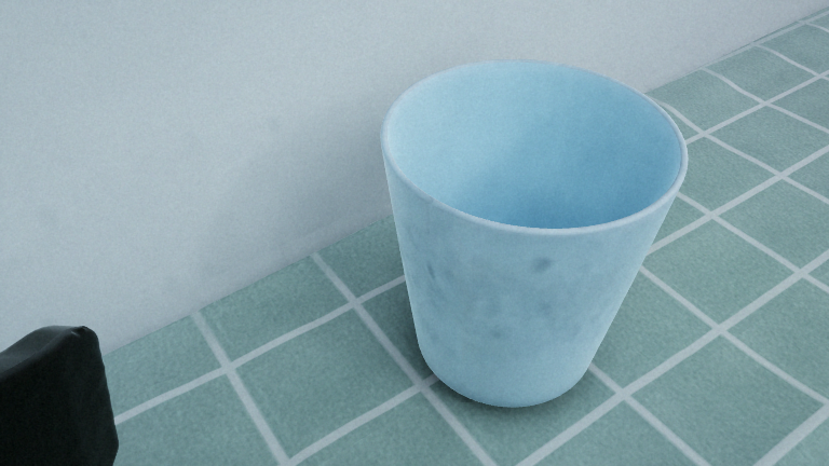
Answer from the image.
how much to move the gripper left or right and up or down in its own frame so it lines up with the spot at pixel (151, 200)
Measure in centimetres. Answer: In the tool frame, pointing the fingers straight at the spot at pixel (151, 200) calls for a shift of 8.7 cm to the left and 1.8 cm down.
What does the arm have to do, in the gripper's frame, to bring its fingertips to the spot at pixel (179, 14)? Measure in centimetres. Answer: 7.0 cm to the left, 3.6 cm up and 11.0 cm forward, gripper frame.
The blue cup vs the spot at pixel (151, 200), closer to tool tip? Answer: That would be the blue cup.
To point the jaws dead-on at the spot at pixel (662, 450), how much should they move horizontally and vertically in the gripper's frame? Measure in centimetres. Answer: Roughly 6.1 cm to the right and 7.8 cm down.
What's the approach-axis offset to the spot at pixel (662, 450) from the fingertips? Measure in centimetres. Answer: Looks like 7.5 cm.
